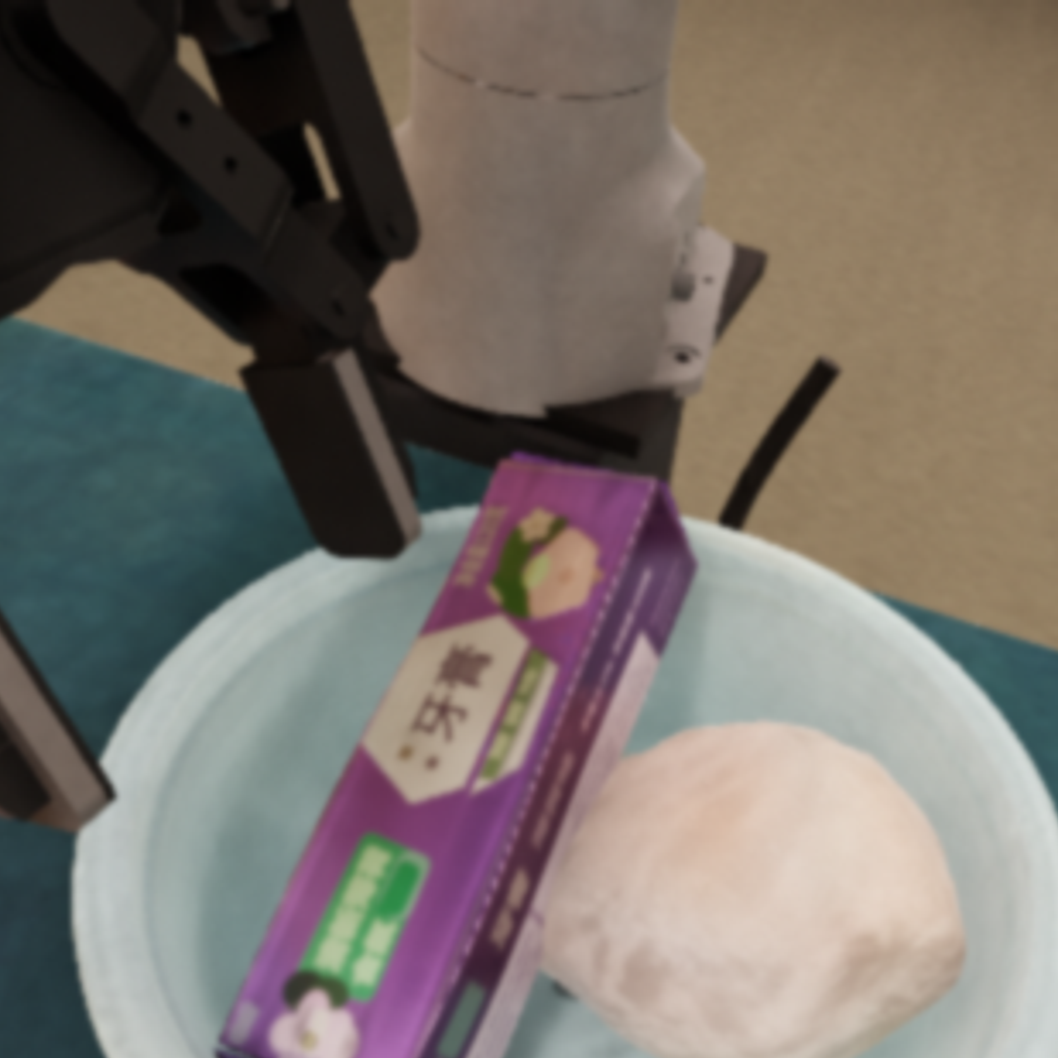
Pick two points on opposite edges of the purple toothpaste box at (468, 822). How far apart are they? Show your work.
Physical size ≈ 6.3 cm
Edges: (345, 769), (560, 863)
Size in the image = sqrt((560 - 345)^2 + (863 - 769)^2) = 235 px
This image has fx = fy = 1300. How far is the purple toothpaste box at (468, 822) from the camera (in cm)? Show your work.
Distance = focal length * physical size / size in the image = 1300 * 6.3 / 235 = 34.9 cm
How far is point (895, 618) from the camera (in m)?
0.412
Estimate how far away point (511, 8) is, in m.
0.489
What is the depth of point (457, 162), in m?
0.539
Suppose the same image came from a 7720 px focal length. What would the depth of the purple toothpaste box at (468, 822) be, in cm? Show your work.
Distance = focal length * physical size / size in the image = 7720 * 6.3 / 235 = 207.0 cm
